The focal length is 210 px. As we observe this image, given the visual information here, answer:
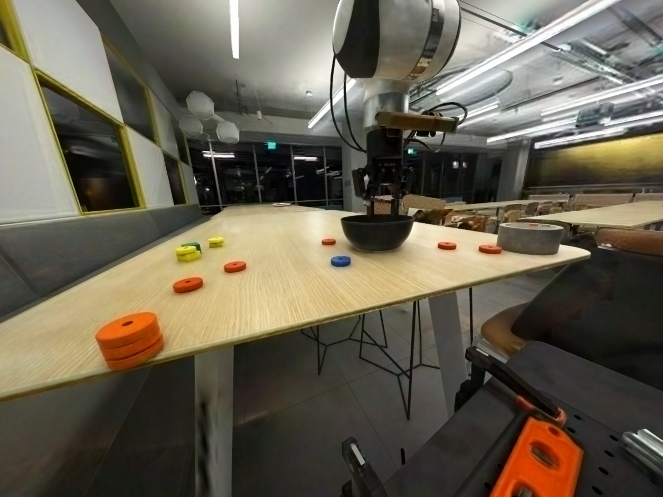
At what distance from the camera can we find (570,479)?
177 mm

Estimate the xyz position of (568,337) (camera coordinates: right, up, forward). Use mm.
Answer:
(563, -212, 494)

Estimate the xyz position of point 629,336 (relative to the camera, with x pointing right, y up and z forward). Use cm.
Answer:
(62.0, -18.4, 43.4)

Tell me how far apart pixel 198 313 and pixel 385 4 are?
16.77 inches

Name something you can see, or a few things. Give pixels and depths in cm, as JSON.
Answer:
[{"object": "orange ring", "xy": [122, 329], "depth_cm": 16.5}, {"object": "black bowl", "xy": [362, 234], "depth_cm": 43.5}, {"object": "grey tape roll", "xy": [545, 239], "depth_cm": 38.1}, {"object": "furniture", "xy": [414, 305], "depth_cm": 98.2}, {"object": "spirit level", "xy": [557, 457], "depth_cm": 19.2}]

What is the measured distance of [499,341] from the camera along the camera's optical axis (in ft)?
1.812

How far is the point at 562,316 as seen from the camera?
0.523m

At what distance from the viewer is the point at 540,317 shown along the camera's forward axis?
54.6cm

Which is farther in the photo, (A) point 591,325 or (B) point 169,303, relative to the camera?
(A) point 591,325

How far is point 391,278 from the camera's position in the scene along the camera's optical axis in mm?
316

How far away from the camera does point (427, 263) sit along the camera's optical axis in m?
0.371

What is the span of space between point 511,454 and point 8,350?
0.478m

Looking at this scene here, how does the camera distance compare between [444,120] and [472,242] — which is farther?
[472,242]

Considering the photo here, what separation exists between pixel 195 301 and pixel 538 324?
774mm

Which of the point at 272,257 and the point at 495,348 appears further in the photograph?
the point at 495,348

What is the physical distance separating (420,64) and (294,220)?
2.808 ft

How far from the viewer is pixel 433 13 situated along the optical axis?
269 mm

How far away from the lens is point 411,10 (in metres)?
0.260
